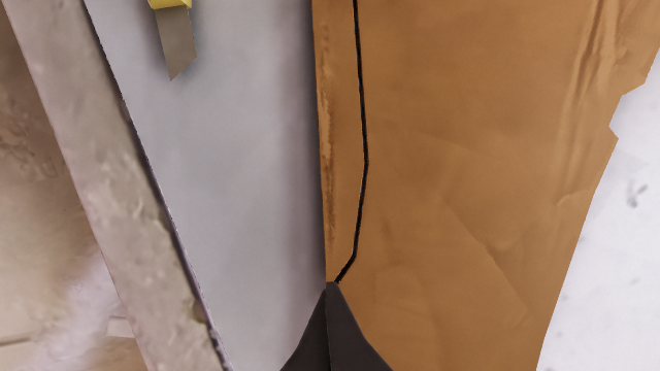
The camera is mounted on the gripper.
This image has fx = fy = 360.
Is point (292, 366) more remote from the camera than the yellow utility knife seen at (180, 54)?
No.
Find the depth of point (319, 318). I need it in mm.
Around 90 mm.
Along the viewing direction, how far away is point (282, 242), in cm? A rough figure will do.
Around 20 cm.
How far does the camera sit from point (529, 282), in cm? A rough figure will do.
Around 19 cm.
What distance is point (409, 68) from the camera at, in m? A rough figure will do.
Around 0.17 m.
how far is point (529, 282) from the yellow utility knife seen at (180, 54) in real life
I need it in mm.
Around 208 mm.
